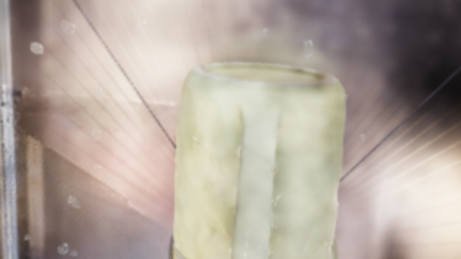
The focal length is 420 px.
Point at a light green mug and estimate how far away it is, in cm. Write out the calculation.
Pixel: (281, 218)
Opposite edges: (174, 178), (337, 188)
Span in the image = sqrt((337 - 174)^2 + (188 - 178)^2) = 163 px
True span ≈ 7.8 cm
Distance = focal length * true span / span in the image = 420 * 7.8 / 163 = 20.1 cm
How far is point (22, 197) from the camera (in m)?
0.285
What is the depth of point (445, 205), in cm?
27.4
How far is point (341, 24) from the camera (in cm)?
25.0
